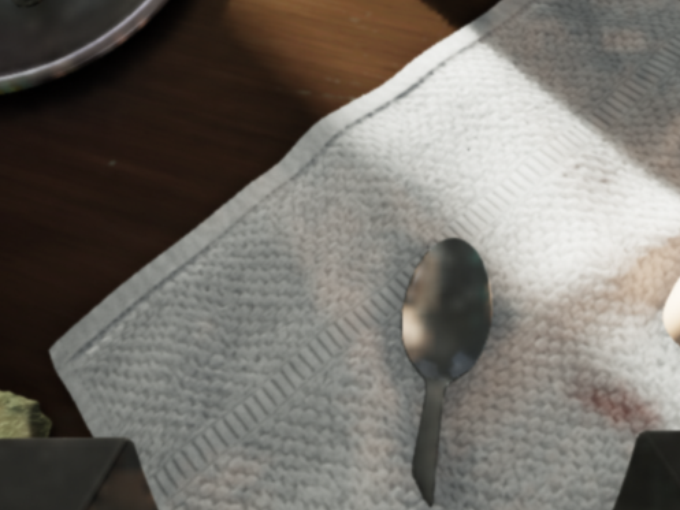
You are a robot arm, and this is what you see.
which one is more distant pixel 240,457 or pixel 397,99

pixel 397,99

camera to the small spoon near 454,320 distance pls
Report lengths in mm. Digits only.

216

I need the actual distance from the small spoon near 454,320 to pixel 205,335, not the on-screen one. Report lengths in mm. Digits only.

88

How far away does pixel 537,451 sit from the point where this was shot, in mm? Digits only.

201

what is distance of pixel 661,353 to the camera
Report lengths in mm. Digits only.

208

